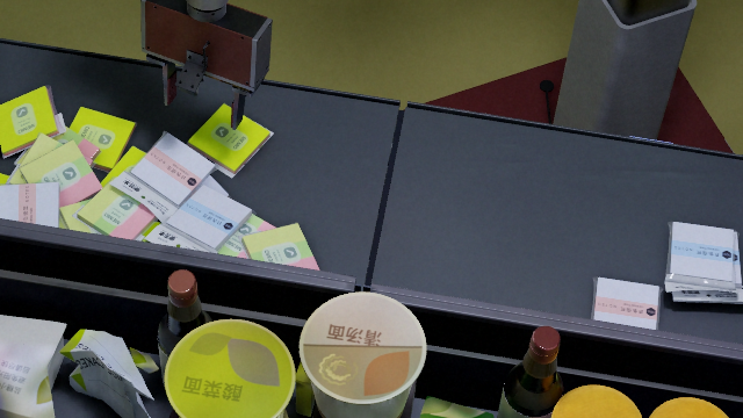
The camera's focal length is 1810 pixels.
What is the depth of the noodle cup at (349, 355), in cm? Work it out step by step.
Actual size ≈ 13.9 cm
Edges: (299, 355), (426, 355)
Size in the image = 426 - 299 = 127 px
Depth = focal length * actual size / size in the image = 1810 * 13.9 / 127 = 198.1 cm
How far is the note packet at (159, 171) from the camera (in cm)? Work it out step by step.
Actual size ≈ 8.3 cm
Edges: (143, 155), (187, 199)
Size in the image = sqrt((187 - 143)^2 + (199 - 155)^2) = 62 px
Depth = focal length * actual size / size in the image = 1810 * 8.3 / 62 = 242.3 cm
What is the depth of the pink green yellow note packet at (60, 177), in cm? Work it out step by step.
Actual size ≈ 7.6 cm
Edges: (47, 153), (74, 203)
Size in the image = sqrt((74 - 47)^2 + (203 - 153)^2) = 57 px
Depth = focal length * actual size / size in the image = 1810 * 7.6 / 57 = 241.3 cm
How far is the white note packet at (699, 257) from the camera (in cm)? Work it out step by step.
Actual size ≈ 8.4 cm
Edges: (667, 257), (734, 258)
Size in the image = sqrt((734 - 667)^2 + (258 - 257)^2) = 67 px
Depth = focal length * actual size / size in the image = 1810 * 8.4 / 67 = 226.9 cm
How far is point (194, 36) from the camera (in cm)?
214.3
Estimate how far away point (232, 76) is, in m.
2.162
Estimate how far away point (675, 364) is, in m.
2.159
